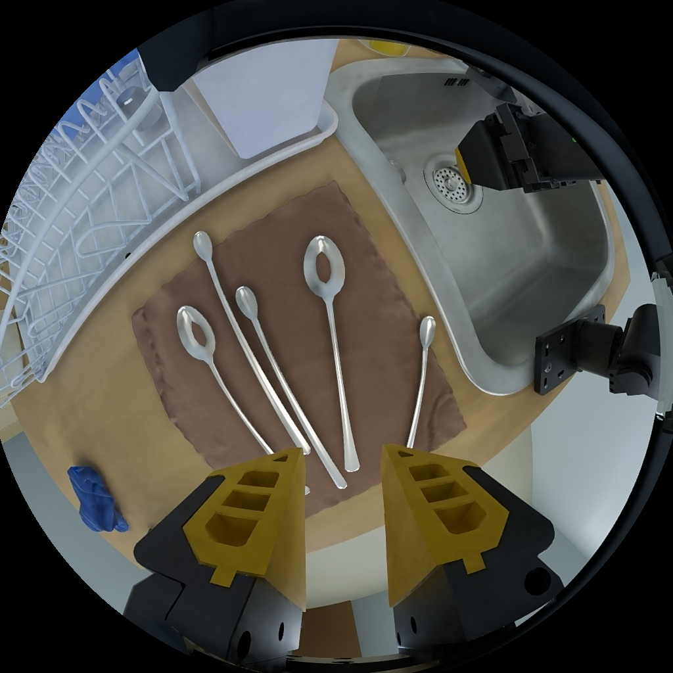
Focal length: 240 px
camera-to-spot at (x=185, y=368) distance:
0.165 m
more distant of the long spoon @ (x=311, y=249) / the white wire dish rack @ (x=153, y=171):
The long spoon
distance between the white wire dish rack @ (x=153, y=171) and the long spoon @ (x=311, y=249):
0.114 m
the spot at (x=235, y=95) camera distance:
0.060 m
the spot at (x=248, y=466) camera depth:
0.065 m
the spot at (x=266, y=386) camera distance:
0.170 m
